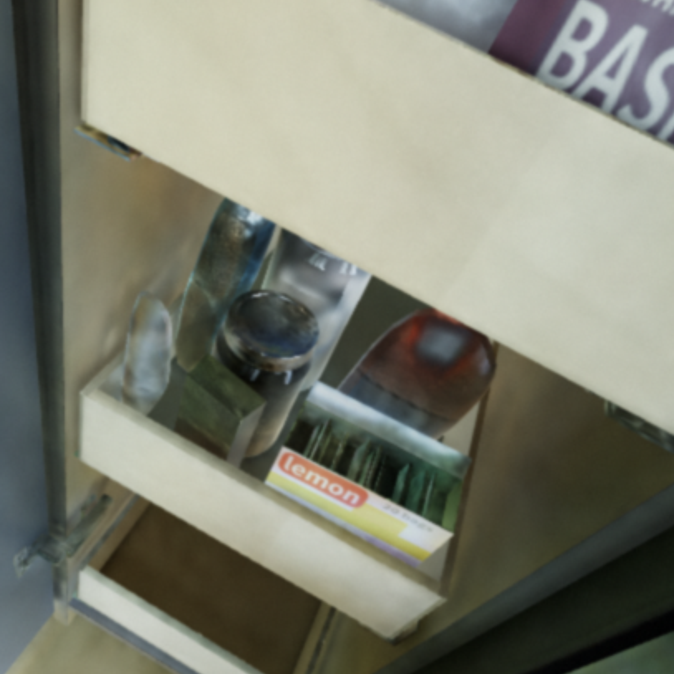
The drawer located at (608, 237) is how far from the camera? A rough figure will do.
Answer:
about 22 cm
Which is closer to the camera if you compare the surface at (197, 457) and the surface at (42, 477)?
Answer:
the surface at (197, 457)
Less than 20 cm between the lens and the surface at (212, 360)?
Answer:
no
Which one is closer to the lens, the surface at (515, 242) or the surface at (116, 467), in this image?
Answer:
the surface at (515, 242)
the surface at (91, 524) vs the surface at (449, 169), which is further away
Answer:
the surface at (91, 524)
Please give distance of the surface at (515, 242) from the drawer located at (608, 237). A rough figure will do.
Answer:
about 3 cm
